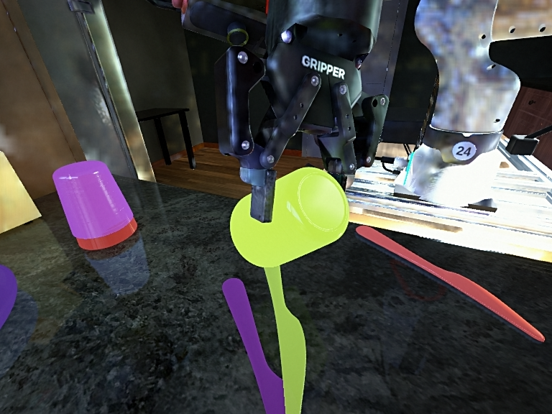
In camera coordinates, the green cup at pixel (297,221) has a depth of 15.3 cm.
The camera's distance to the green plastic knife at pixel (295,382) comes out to 16.2 cm.
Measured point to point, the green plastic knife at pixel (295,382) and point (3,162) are 47.0 cm apart.
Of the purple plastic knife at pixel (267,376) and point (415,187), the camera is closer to the purple plastic knife at pixel (267,376).
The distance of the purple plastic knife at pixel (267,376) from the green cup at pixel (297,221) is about 11.2 cm.
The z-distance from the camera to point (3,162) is 30.8 cm.
